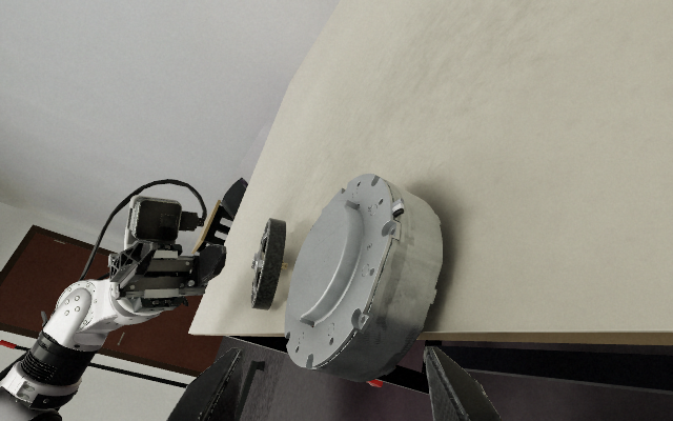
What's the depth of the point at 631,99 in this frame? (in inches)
4.2 inches
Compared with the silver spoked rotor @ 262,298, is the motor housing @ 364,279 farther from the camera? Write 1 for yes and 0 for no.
0
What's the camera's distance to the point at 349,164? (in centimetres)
30.8 centimetres
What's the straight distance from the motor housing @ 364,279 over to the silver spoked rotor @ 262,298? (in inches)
7.5 inches
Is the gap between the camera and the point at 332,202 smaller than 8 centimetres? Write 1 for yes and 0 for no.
0
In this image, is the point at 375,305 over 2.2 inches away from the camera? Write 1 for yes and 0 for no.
1
